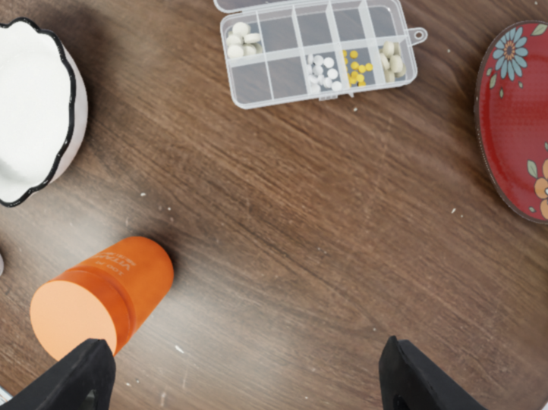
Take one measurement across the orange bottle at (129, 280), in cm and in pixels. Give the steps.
True span ≈ 4.8 cm
Edge pixels: (103, 249), (154, 309)
Span in pixels = √((154 − 103)² + (309 − 249)²) = 79 px
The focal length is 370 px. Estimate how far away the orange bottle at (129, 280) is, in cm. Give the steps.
Distance = focal length × true span / span in pixels = 370 × 4.8 / 79 = 22.5 cm
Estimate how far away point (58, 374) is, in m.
0.07
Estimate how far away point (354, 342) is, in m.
0.25
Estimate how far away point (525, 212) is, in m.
0.21
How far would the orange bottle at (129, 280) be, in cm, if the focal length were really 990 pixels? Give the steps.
Distance = focal length × true span / span in pixels = 990 × 4.8 / 79 = 60.2 cm
